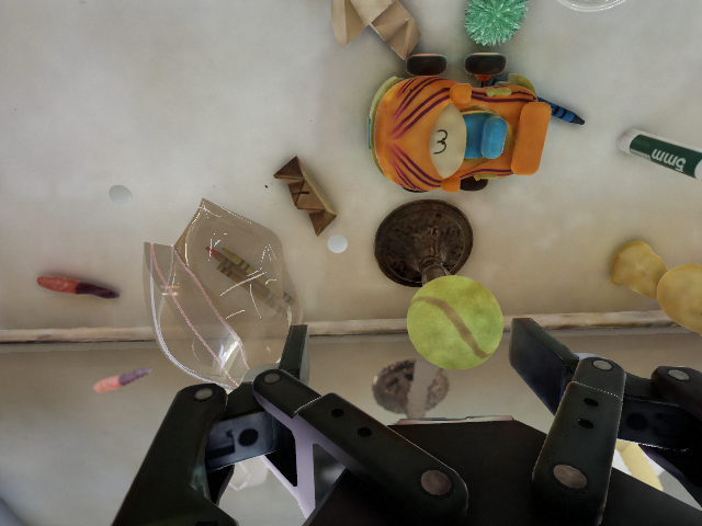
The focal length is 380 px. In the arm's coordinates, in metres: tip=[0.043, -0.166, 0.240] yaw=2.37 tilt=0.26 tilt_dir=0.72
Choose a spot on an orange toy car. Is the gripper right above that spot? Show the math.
Orange toy car: at (474, 146)
Where the gripper would land: (375, 188)
Error right in the image ≈ 0.066 m
Error up in the image ≈ 0.047 m
Image right, in the arm's axes = (cos(yaw), sin(yaw)) = (cos(2.37), sin(2.37)) = (-0.717, 0.697)
Image up, in the arm's axes = (-sin(yaw), cos(yaw)) = (-0.697, -0.717)
Move = error right × image right + error up × image up = 0.066 × (-0.717, 0.697) + 0.047 × (-0.697, -0.717) = (-0.080, 0.012) m
Goal = tip + move = (0.043, -0.166) + (-0.080, 0.012) = (-0.037, -0.154) m
Length of the move = √((-0.080)² + 0.012²) = 0.081 m
Lined up (within 0.02 m)? 0.081 ≥ 0.02, so no
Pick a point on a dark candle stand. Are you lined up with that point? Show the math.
Dark candle stand: at (402, 246)
Where the gripper would land: (375, 188)
Error right in the image ≈ 0.024 m
Error up in the image ≈ -0.049 m
Image right, in the arm's axes = (cos(yaw), sin(yaw)) = (cos(2.37), sin(2.37)) = (-0.717, 0.697)
Image up, in the arm's axes = (-sin(yaw), cos(yaw)) = (-0.697, -0.717)
Move = error right × image right + error up × image up = 0.024 × (-0.717, 0.697) + (-0.049) × (-0.697, -0.717) = (0.017, 0.052) m
Goal = tip + move = (0.043, -0.166) + (0.017, 0.052) = (0.060, -0.114) m
Length of the move = √(0.017² + 0.052²) = 0.055 m
Lined up (within 0.02 m)? 0.055 ≥ 0.02, so no
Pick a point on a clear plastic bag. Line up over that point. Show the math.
Clear plastic bag: at (196, 317)
Where the gripper would land: (375, 188)
Error right in the image ≈ -0.131 m
Error up in the image ≈ -0.052 m
Image right, in the arm's axes = (cos(yaw), sin(yaw)) = (cos(2.37), sin(2.37)) = (-0.717, 0.697)
Image up, in the arm's axes = (-sin(yaw), cos(yaw)) = (-0.697, -0.717)
Move = error right × image right + error up × image up = -0.131 × (-0.717, 0.697) + (-0.052) × (-0.697, -0.717) = (0.130, -0.054) m
Goal = tip + move = (0.043, -0.166) + (0.130, -0.054) = (0.173, -0.220) m
Length of the move = √(0.130² + (-0.054)²) = 0.141 m
Lined up before moving (within 0.02 m)? 0.141 ≥ 0.02, so no
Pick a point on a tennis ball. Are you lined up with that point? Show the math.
Tennis ball: at (466, 328)
Where the gripper would land: (375, 188)
Error right in the image ≈ 0.046 m
Error up in the image ≈ -0.039 m
Image right, in the arm's axes = (cos(yaw), sin(yaw)) = (cos(2.37), sin(2.37)) = (-0.717, 0.697)
Image up, in the arm's axes = (-sin(yaw), cos(yaw)) = (-0.697, -0.717)
Move = error right × image right + error up × image up = 0.046 × (-0.717, 0.697) + (-0.039) × (-0.697, -0.717) = (-0.006, 0.060) m
Goal = tip + move = (0.043, -0.166) + (-0.006, 0.060) = (0.037, -0.106) m
Length of the move = √((-0.006)² + 0.060²) = 0.060 m
Lined up (within 0.02 m)? 0.060 ≥ 0.02, so no
